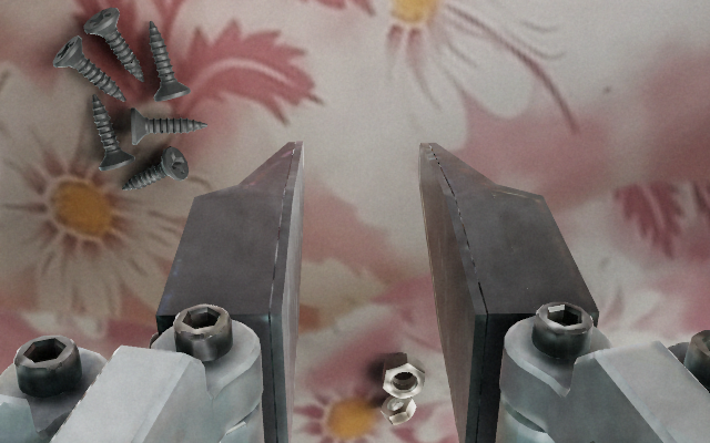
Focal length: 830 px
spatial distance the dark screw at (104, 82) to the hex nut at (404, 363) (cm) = 10
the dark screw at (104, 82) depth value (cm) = 18
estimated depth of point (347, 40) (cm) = 18
